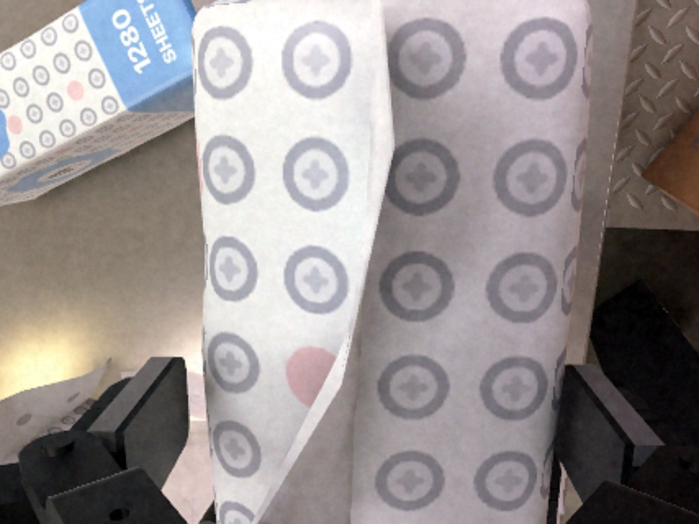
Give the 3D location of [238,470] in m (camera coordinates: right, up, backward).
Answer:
(-0.026, -0.049, -0.148)

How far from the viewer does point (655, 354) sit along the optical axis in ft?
3.342

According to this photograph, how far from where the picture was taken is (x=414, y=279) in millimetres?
125

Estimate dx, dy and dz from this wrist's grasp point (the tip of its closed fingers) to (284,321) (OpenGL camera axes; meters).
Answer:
(-0.019, 0.017, 0.017)

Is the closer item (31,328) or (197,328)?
(197,328)

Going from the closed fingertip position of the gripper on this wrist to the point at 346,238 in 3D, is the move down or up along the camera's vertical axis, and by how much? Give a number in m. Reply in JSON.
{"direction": "up", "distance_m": 0.035}

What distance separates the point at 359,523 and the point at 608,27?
0.490m

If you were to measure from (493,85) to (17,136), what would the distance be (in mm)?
459

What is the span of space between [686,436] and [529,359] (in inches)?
31.58

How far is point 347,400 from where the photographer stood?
123 millimetres

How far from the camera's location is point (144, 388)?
0.410 ft

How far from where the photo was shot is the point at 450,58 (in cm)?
11.6

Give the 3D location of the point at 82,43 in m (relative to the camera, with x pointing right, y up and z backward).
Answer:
(-0.190, 0.155, -0.443)

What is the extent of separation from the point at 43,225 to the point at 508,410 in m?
0.659

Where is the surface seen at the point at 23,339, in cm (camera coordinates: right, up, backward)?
(-37.8, -9.0, -72.1)

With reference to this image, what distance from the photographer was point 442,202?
121 mm

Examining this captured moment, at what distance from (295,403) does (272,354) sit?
0.012 meters

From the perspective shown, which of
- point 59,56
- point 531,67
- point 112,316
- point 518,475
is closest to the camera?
point 531,67

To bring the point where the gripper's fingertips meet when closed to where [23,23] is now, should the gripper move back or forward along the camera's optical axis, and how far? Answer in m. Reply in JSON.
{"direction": "forward", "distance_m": 0.468}

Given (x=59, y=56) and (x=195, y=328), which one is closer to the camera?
(x=59, y=56)

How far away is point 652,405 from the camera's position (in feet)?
2.981

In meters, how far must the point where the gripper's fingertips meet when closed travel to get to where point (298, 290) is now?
0.035

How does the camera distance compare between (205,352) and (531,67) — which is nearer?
(531,67)

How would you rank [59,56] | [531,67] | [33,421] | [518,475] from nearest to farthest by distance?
[531,67], [518,475], [59,56], [33,421]

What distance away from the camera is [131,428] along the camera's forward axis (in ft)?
0.368

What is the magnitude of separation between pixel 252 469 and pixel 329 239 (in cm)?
5.9

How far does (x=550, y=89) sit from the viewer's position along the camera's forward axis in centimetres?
11.6
